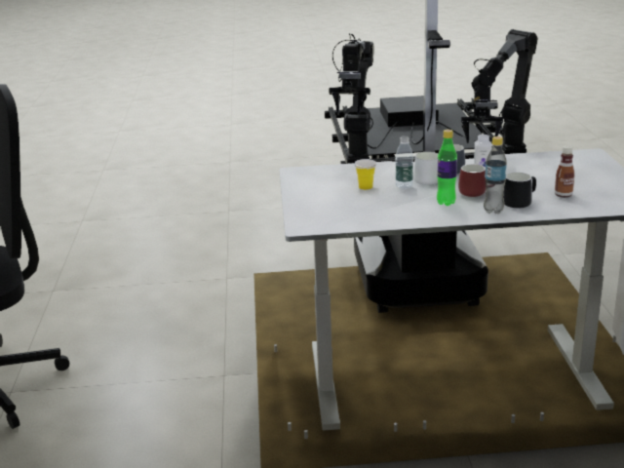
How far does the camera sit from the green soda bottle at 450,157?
8.7ft
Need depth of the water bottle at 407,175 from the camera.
9.4ft
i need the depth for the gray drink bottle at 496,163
8.4ft
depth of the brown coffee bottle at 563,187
9.0ft
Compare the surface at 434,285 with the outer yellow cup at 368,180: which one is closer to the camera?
the outer yellow cup at 368,180
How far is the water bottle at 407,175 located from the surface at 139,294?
5.1ft
